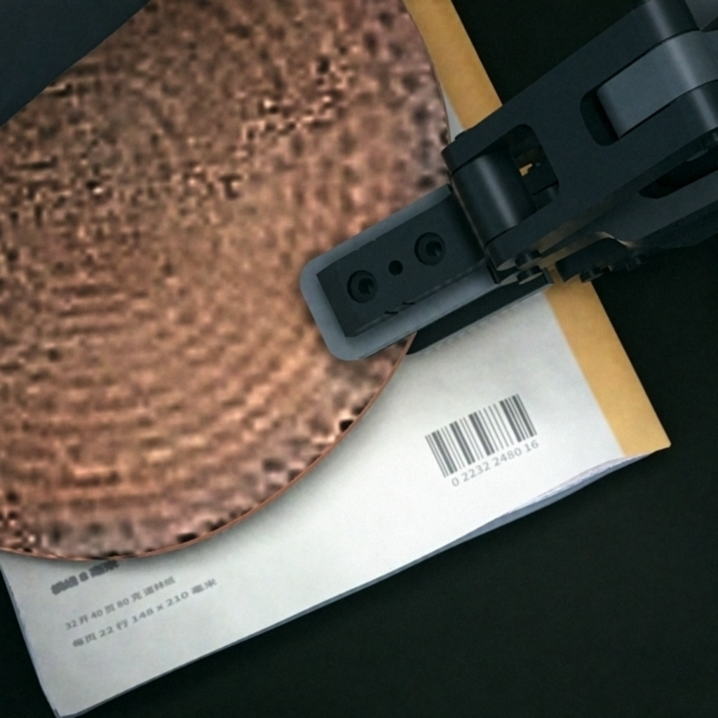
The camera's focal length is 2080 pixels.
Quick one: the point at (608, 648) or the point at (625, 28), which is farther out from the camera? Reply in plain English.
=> Measured from the camera, the farther of the point at (625, 28) and the point at (608, 648) is the point at (608, 648).
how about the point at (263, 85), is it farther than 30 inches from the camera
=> no
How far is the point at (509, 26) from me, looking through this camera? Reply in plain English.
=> From the viewpoint of this photo, the point at (509, 26) is 19 inches away.
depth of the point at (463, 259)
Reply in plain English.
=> Relative to the camera, the point at (463, 259) sits at a depth of 16 inches.
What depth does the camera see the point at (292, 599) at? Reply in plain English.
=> The point at (292, 599) is at a depth of 18 inches.
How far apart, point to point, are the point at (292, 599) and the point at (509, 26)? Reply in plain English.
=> The point at (509, 26) lies at a distance from the point at (292, 599) of about 6 inches.
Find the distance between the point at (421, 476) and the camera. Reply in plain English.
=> The point at (421, 476) is at a depth of 18 inches.
